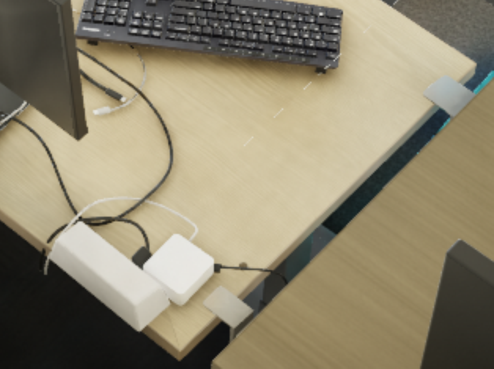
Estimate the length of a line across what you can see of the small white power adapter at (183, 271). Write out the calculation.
Real size ≈ 8.6 cm
Edge pixels: (159, 248), (199, 287)
Size in pixels = √((199 − 159)² + (287 − 248)²) = 56 px
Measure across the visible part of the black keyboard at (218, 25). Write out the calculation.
Real size ≈ 43.3 cm
Edge pixels: (82, 9), (341, 41)
Size in pixels = √((341 − 82)² + (41 − 9)²) = 261 px
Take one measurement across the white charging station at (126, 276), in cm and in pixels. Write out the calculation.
Real size ≈ 18.8 cm
Edge pixels: (70, 229), (164, 308)
Size in pixels = √((164 − 70)² + (308 − 229)²) = 123 px
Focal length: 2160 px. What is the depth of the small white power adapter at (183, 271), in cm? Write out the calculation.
Distance = focal length × real size / size in pixels = 2160 × 8.6 / 56 = 331.7 cm
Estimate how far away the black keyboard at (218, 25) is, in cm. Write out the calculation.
Distance = focal length × real size / size in pixels = 2160 × 43.3 / 261 = 358.3 cm
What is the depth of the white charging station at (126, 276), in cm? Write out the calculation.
Distance = focal length × real size / size in pixels = 2160 × 18.8 / 123 = 330.1 cm
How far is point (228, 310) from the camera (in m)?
3.277
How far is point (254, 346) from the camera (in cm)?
319.4
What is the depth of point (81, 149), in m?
3.464
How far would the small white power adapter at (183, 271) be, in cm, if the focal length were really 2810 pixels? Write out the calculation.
Distance = focal length × real size / size in pixels = 2810 × 8.6 / 56 = 431.5 cm
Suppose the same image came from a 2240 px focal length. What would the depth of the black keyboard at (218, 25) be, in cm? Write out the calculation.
Distance = focal length × real size / size in pixels = 2240 × 43.3 / 261 = 371.6 cm
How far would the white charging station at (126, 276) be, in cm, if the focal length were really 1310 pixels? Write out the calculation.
Distance = focal length × real size / size in pixels = 1310 × 18.8 / 123 = 200.2 cm
